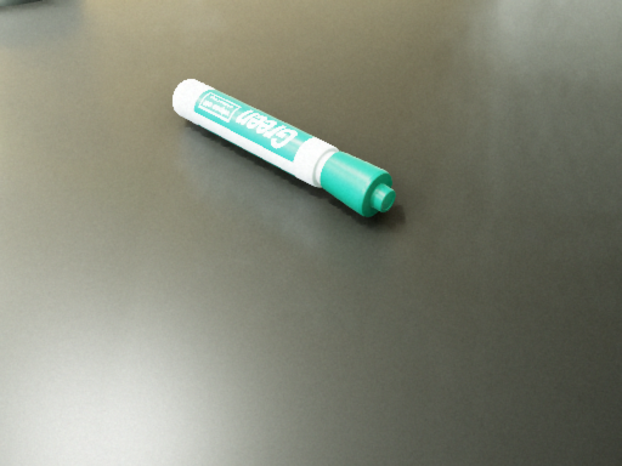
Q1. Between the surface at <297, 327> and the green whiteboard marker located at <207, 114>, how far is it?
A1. 5 inches

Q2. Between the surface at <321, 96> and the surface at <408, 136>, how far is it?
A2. 2 inches

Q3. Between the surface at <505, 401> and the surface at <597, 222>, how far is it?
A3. 4 inches

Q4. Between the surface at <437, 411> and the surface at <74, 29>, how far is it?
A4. 14 inches

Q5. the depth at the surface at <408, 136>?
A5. 9 inches

